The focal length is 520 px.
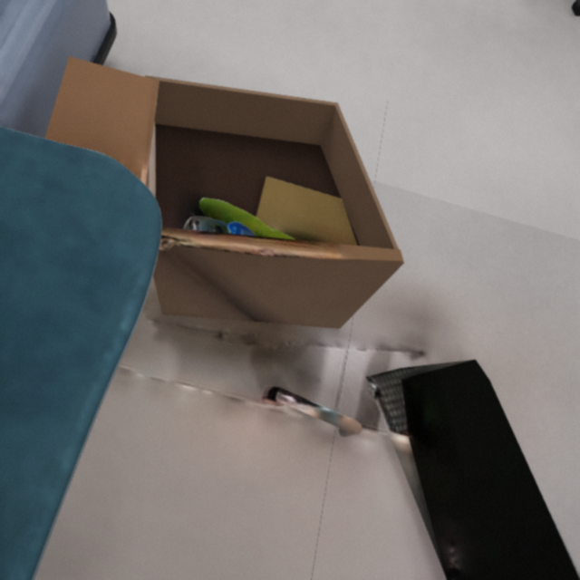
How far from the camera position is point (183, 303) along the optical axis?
1.013m

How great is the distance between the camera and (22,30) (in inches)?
33.69

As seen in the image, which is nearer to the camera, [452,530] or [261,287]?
[261,287]

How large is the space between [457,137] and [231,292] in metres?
0.819

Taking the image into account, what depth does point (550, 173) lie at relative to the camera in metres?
1.395

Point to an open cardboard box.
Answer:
[96,115]

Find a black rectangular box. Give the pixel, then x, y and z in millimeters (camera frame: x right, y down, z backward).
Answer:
[473, 437], at (376, 302, -1061)

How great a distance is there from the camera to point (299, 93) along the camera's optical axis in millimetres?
1345

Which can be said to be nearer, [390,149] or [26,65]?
[26,65]

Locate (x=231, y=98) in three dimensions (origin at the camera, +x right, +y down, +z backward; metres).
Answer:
(-0.097, -0.317, -0.855)

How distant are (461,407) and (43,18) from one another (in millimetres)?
1072

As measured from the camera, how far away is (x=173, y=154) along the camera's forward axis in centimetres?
90.8

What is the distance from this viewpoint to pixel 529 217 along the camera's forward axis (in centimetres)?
133.6

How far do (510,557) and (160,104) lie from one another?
3.463 ft

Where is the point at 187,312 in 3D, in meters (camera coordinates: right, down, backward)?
(-0.213, 0.046, -1.070)

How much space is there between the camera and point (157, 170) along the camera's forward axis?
0.893 m

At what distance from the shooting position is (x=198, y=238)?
2.427ft

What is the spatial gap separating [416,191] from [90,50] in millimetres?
808

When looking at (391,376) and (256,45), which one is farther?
(256,45)
